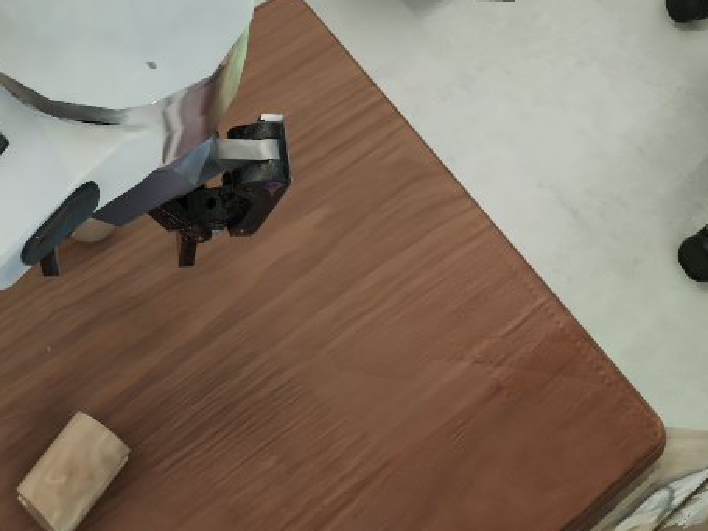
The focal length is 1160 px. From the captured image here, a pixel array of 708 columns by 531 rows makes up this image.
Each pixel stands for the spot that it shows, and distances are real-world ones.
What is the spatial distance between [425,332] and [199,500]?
0.151 meters

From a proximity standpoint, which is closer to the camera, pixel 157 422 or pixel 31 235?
pixel 31 235

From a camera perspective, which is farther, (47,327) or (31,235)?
(47,327)

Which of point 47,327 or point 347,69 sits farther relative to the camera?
point 347,69

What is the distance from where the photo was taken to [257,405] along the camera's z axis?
595 millimetres

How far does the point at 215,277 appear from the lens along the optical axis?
616 millimetres

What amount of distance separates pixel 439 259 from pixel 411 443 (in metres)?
0.106

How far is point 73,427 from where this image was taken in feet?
1.790

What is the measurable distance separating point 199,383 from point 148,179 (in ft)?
0.704

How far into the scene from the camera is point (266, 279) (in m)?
0.622

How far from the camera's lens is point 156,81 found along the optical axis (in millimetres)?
322

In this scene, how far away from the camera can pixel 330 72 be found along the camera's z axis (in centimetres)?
67.6

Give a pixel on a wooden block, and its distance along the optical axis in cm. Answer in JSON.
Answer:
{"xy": [97, 449], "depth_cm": 54.0}

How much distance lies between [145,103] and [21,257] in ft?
0.198

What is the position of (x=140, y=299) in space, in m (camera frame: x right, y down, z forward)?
(-0.112, 0.018, 0.604)

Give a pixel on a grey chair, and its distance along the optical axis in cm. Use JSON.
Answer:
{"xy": [694, 253], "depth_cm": 150.3}

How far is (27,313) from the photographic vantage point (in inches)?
23.21

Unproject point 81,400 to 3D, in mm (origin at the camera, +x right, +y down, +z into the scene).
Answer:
(-137, 68, 579)

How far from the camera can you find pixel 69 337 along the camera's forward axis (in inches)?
23.20
